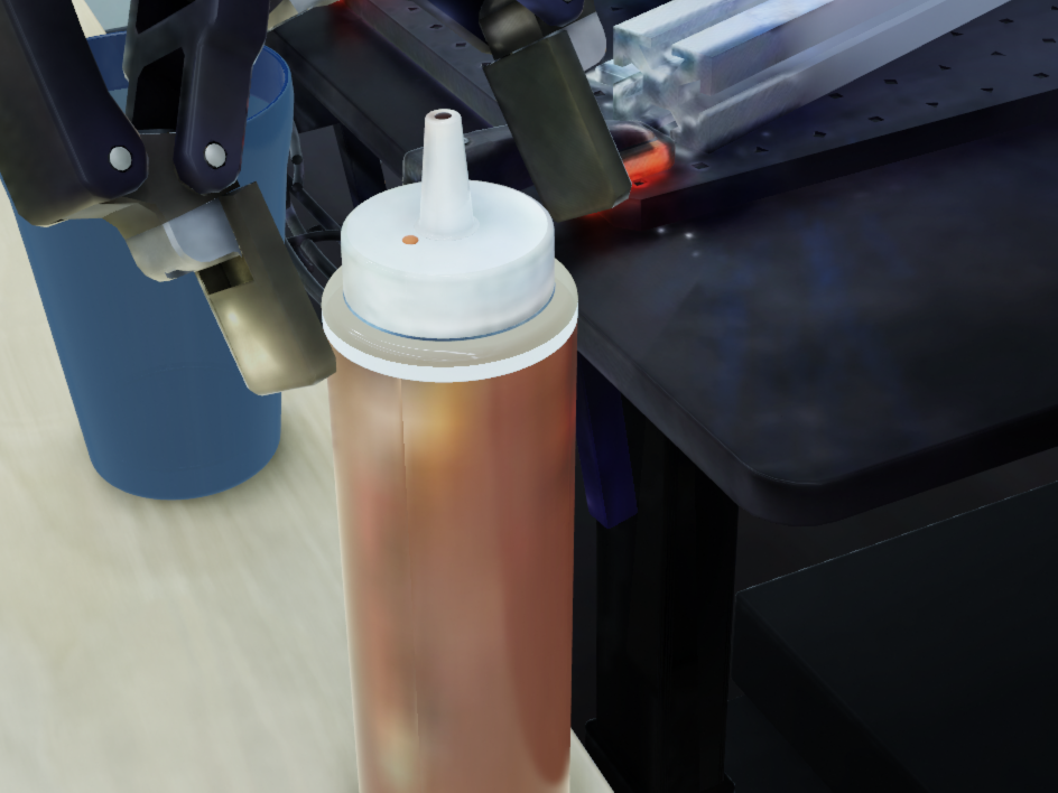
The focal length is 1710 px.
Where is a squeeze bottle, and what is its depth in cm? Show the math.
Location: (420, 506)
Edges: (338, 525), (573, 525)
Span in the image = 573 - 338 = 235 px
Actual span ≈ 4.7 cm
Depth = focal length * actual span / span in the image = 1710 * 4.7 / 235 = 34.2 cm
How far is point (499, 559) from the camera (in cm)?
33.2
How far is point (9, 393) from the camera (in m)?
0.565
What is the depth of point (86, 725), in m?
0.432
